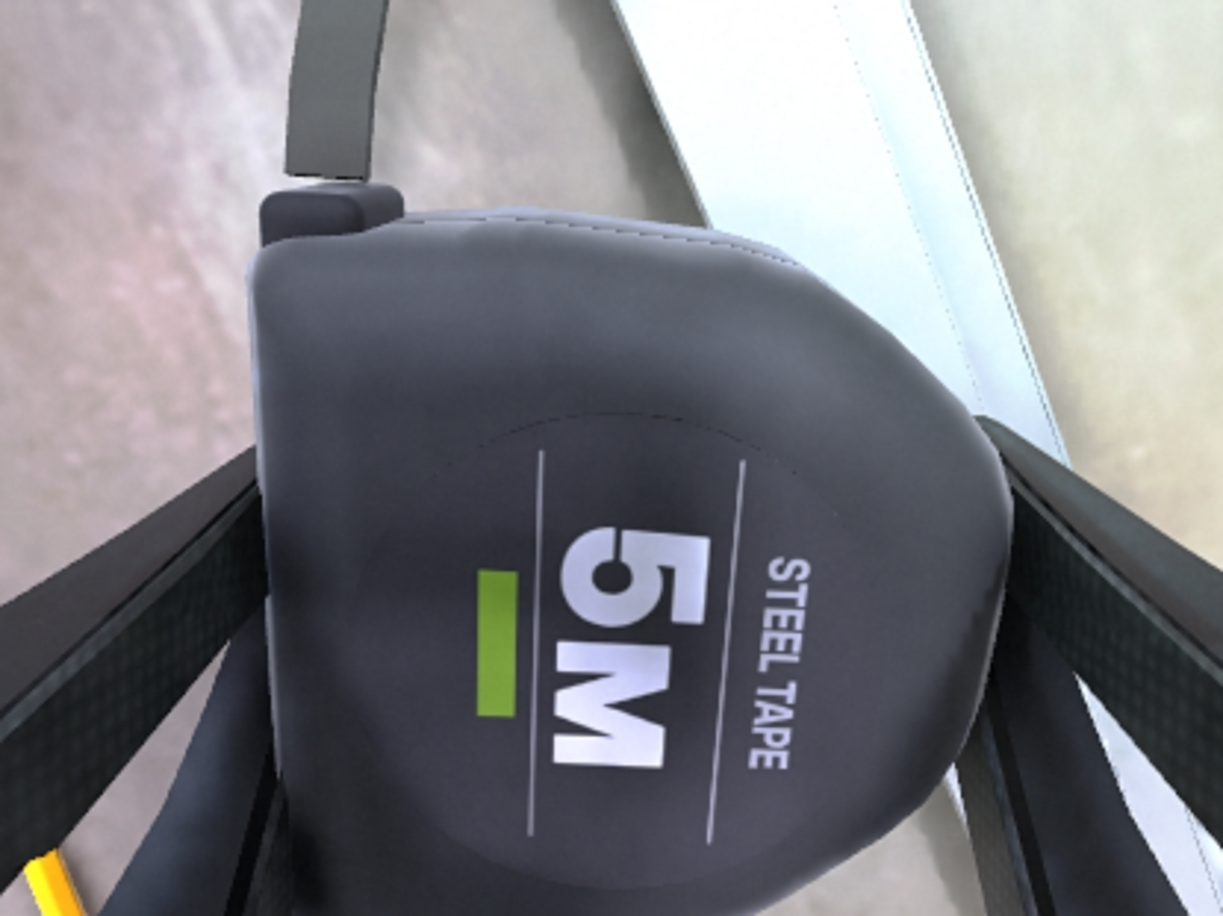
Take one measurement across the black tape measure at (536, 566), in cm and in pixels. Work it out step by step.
Real size ≈ 5.9 cm
Edges: (268, 566), (1007, 566)
Size in the image = 1007 - 268 = 739 px
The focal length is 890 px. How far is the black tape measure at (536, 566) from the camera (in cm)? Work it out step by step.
Depth = focal length × real size / size in the image = 890 × 5.9 / 739 = 7.1 cm
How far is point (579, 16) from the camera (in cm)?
15.6
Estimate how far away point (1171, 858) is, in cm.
18.0
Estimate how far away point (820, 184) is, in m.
0.145
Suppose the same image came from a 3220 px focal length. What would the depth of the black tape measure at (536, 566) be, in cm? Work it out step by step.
Depth = focal length × real size / size in the image = 3220 × 5.9 / 739 = 25.7 cm
